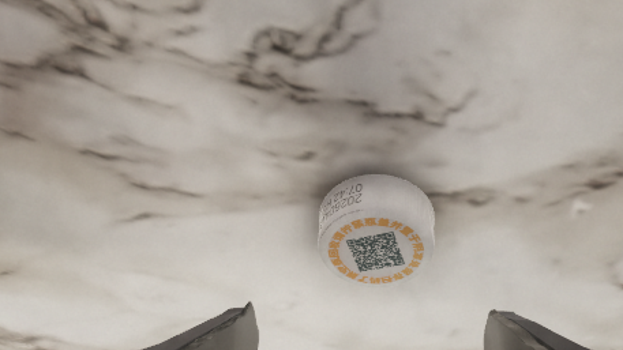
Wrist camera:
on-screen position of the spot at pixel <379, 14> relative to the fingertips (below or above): above
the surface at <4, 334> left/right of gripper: left
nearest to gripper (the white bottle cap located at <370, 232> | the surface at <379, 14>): the white bottle cap located at <370, 232>
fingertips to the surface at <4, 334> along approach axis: 1.4 inches
